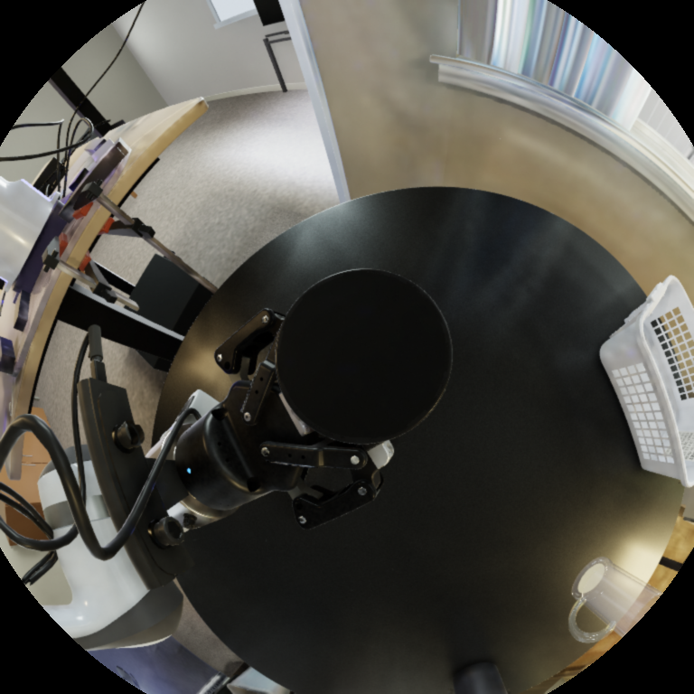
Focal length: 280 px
Does the black round lid seen at <344, 348> lie farther from the camera than pixel <244, 449>? True or false?

false

For this image, determine the depth of pixel <153, 501>. Report lengths in meters. Number only.

0.122

Not the pixel distance, the real one: how far is the black round lid seen at <344, 348> from the white container seen at <645, 362>? Report lengths in meters. Number only.

0.389

Distance of pixel <566, 450> relative to pixel <272, 232>? Report lengths in meters. Number only.

1.533

is the camera less than 0.09 m away from the white container seen at <645, 362>
True or false?

false

Find the depth of pixel <566, 450>. Report lengths in meters. Number only.

0.284

What distance separates pixel <627, 360> from pixel <482, 527>? Report lengths in meters. Number only.

0.303

